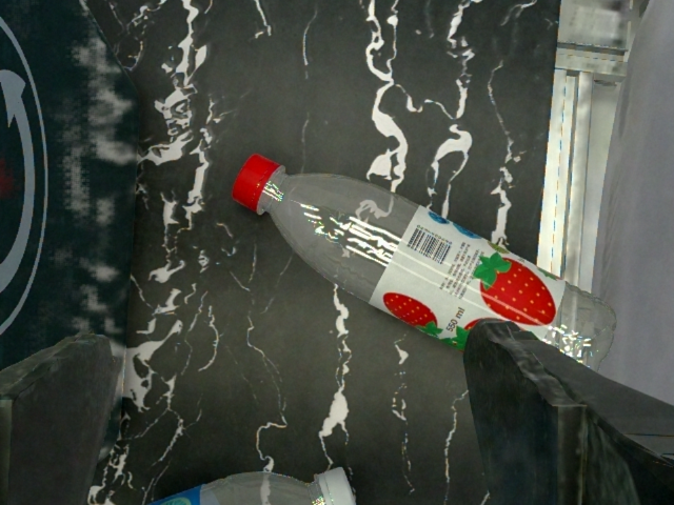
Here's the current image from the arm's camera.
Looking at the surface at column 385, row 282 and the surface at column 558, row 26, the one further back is the surface at column 558, row 26.
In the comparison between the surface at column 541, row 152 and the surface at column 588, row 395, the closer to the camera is the surface at column 588, row 395.
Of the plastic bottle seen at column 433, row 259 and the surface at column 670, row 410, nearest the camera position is the surface at column 670, row 410.
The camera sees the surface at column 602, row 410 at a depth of 9.2cm.
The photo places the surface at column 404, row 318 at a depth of 43.6cm.
